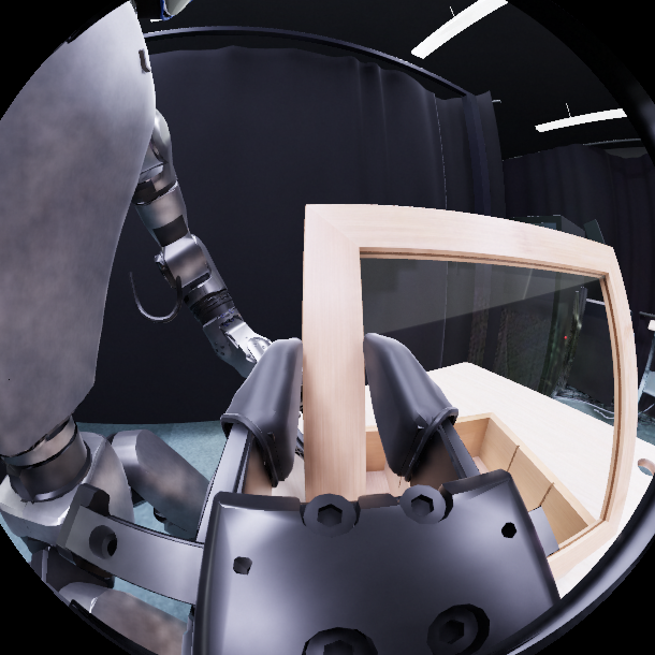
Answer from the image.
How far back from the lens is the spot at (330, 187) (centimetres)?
117.3
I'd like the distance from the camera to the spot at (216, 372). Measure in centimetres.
119.7
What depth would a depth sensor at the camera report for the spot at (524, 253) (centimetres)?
11.0
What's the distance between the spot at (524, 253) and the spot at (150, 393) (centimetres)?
145.3
